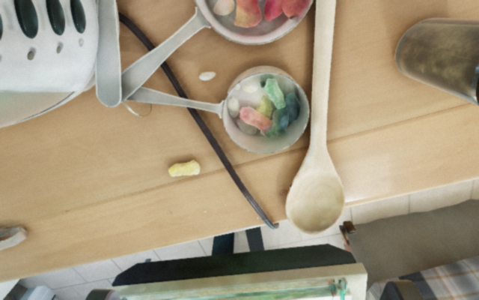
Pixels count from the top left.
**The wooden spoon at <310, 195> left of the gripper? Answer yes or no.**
no

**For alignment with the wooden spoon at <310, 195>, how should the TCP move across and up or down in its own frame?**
right 62 mm / down 67 mm

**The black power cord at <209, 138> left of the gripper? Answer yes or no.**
yes

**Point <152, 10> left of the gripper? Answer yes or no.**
yes

